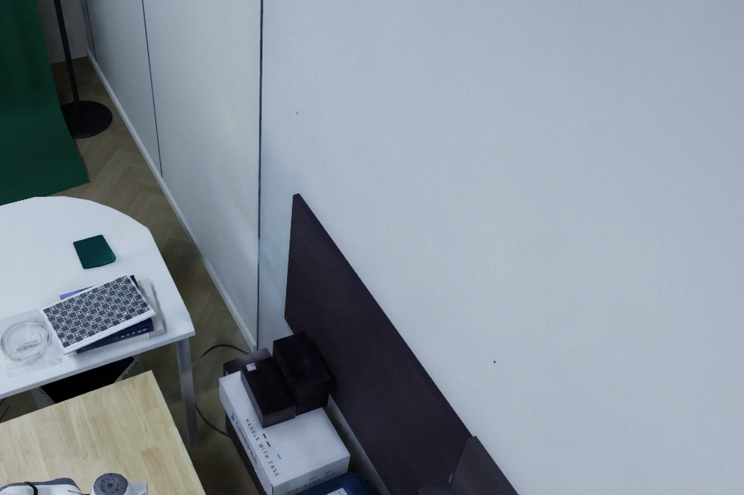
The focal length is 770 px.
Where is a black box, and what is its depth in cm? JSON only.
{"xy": [273, 399], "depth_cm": 237.5}
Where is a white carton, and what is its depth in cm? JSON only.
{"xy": [298, 444], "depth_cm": 235.1}
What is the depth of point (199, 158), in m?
3.180
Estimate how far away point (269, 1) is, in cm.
204.4
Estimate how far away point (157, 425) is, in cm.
223.5
